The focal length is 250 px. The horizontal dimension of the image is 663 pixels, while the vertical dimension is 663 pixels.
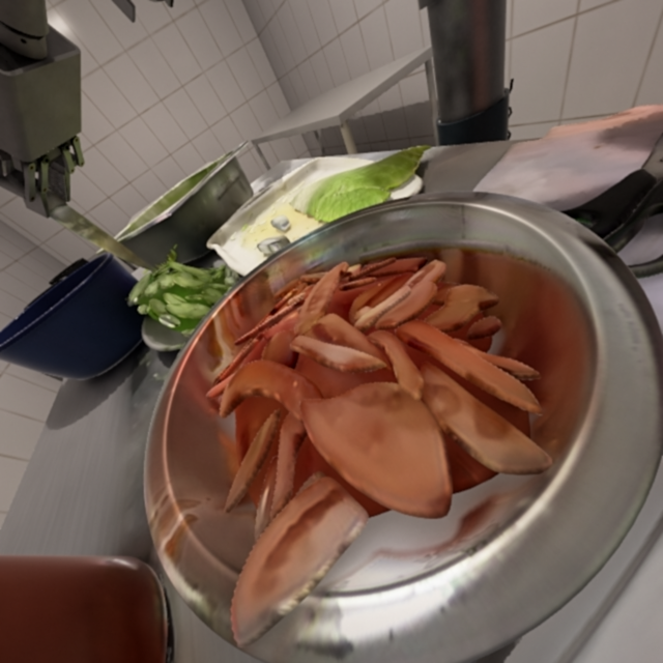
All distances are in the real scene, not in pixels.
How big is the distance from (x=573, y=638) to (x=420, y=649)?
36 mm

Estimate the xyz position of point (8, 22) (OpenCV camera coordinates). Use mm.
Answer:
(-264, -253, 208)

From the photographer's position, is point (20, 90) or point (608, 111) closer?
point (20, 90)

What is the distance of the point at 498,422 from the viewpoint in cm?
8.6

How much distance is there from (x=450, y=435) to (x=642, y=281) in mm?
132

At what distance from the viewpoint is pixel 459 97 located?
1.821 feet

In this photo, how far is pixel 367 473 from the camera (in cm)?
9.1

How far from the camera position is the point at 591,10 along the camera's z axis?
959mm

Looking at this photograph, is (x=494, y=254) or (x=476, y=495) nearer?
(x=476, y=495)

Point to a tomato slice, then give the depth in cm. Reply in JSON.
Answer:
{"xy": [454, 359], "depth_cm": 10.0}

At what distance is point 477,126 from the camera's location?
1.889 feet

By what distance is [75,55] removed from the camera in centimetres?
26.0

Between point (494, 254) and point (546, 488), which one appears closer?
point (546, 488)

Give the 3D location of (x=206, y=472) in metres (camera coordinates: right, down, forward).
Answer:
(-0.071, 0.080, 0.144)

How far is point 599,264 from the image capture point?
10.2 cm

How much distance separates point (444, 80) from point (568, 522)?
0.79m

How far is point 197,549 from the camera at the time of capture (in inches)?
3.97

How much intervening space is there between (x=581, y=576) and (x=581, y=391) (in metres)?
0.05
